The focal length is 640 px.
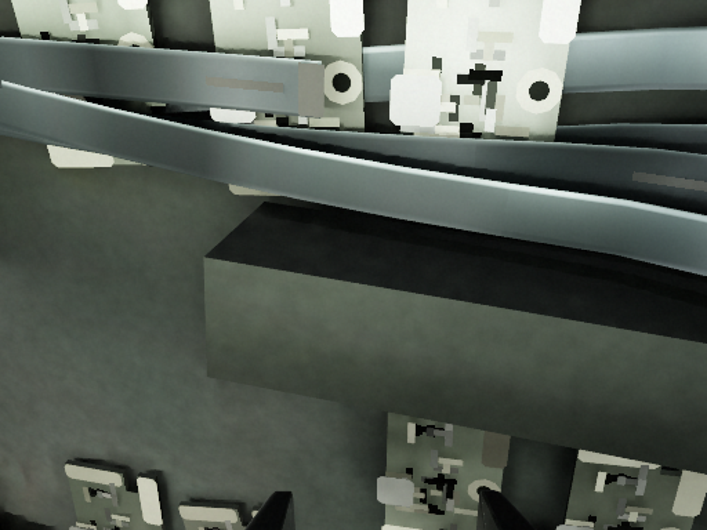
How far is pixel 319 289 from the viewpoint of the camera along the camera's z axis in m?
0.079

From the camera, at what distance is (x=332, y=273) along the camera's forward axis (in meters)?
0.079

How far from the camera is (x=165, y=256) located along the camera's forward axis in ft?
0.360

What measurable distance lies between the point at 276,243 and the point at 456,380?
3.0 cm

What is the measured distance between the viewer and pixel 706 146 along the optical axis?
3.15 inches

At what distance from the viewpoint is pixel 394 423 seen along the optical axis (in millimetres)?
112

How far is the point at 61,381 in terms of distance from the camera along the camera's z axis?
128 millimetres

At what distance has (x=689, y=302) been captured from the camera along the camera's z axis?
82 millimetres

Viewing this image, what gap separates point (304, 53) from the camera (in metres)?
0.087

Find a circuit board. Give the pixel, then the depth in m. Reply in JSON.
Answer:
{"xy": [21, 112], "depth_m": 0.096}

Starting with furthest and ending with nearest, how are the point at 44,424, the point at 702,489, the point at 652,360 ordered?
the point at 44,424 → the point at 702,489 → the point at 652,360

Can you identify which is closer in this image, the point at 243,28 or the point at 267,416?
the point at 243,28

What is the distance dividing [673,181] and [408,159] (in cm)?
3.3

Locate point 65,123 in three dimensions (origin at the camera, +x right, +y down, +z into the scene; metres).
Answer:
(-0.043, -0.021, 0.094)

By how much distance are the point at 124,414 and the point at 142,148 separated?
6.2 cm

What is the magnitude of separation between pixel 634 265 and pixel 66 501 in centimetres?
13.1

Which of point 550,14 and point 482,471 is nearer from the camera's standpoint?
point 550,14

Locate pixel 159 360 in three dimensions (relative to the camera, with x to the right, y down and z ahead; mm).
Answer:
(-37, 18, 121)
